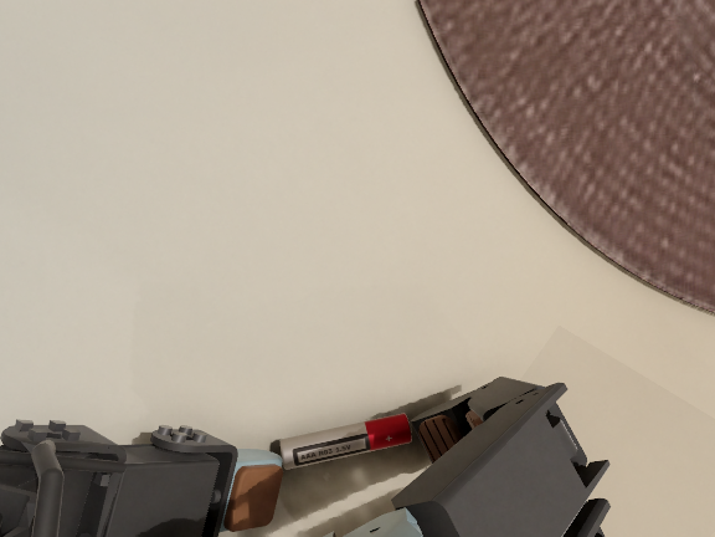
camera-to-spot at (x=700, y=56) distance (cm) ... 18
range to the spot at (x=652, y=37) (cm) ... 18
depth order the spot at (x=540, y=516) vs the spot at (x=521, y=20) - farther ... spot at (x=521, y=20)
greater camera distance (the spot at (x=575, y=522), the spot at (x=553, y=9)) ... spot at (x=553, y=9)
